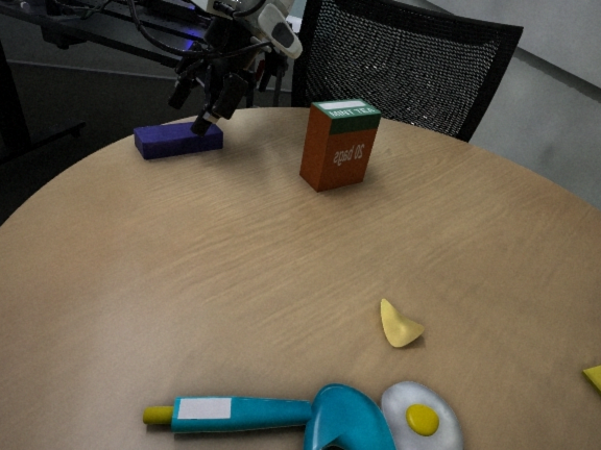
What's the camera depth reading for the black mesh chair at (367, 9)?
It's about 86.8 cm away.
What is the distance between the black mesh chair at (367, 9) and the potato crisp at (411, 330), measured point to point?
roughly 74.4 cm
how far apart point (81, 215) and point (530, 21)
About 117.9 cm apart.
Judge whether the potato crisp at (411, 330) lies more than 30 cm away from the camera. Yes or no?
Yes.
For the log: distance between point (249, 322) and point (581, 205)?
Around 65.0 cm, point to point.
